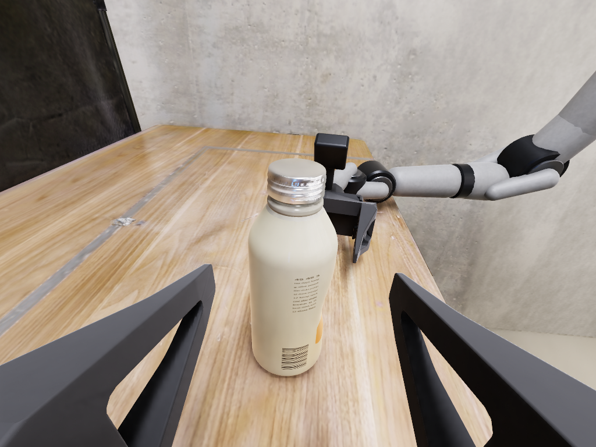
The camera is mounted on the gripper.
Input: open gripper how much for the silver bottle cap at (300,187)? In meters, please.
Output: Probably around 0.037 meters.
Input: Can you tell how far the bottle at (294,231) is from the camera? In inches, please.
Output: Estimated at 7.1 inches.
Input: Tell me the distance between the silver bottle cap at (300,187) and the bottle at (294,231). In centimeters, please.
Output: The distance is about 2.9 centimeters.
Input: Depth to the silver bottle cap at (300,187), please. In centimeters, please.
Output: Maybe 16.9 centimeters.
